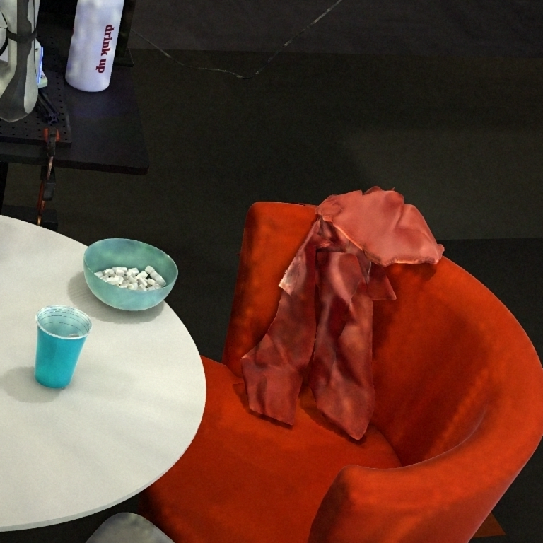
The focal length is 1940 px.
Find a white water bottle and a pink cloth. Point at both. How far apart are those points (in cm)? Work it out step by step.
White water bottle: at (100, 20), depth: about 387.7 cm
Pink cloth: at (355, 271), depth: about 378.5 cm
Difference in the image plane: about 71.4 cm
Depth difference = 387.7 - 378.5 = 9.2 cm
Total distance = sqrt(difference in the image plane^2 + depth difference^2) = sqrt(71.4^2 + 9.2^2) = 72.0 cm
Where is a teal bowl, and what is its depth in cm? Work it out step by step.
Position in the image: (140, 256)
Opposite edges: (84, 274), (177, 274)
Size in the image = 177 - 84 = 93 px
Actual size: about 17.3 cm
Distance from the camera = focal length * actual size / size in the image = 1940 * 17.3 / 93 = 360.9 cm
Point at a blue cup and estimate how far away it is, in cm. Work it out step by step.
Position in the image: (56, 373)
Opposite edges: (63, 387), (64, 305)
Size in the image = sqrt((64 - 63)^2 + (387 - 305)^2) = 82 px
Actual size: about 13.7 cm
Distance from the camera = focal length * actual size / size in the image = 1940 * 13.7 / 82 = 324.1 cm
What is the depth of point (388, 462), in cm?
379.7
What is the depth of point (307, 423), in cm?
384.2
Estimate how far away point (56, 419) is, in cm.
317.2
